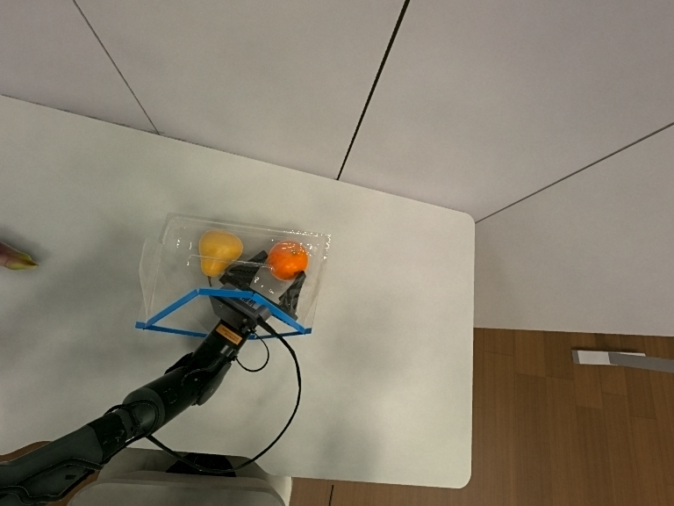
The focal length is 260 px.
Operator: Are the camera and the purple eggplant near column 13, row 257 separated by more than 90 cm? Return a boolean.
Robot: False
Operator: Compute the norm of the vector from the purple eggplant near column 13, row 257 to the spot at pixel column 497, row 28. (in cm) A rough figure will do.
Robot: 76 cm
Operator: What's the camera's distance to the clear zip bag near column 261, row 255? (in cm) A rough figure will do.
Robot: 40 cm
